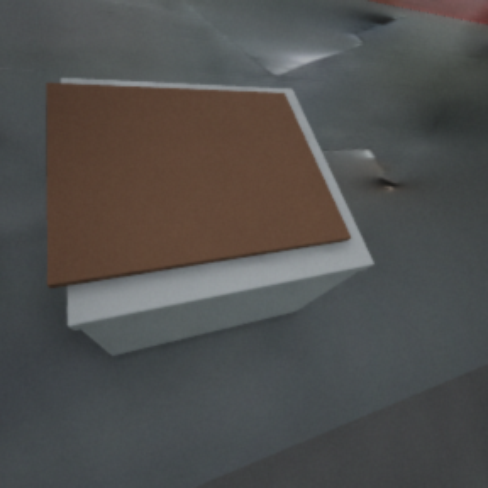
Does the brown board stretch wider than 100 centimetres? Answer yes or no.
no
